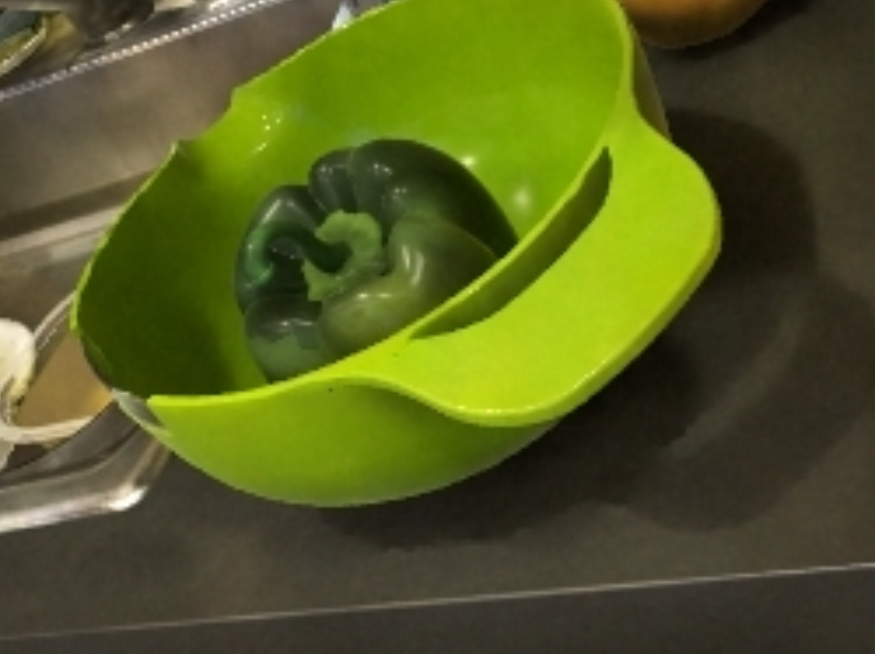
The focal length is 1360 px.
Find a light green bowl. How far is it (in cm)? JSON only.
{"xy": [169, 316], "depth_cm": 45.1}
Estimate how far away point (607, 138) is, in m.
0.341
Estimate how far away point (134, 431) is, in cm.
51.9
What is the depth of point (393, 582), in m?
0.396
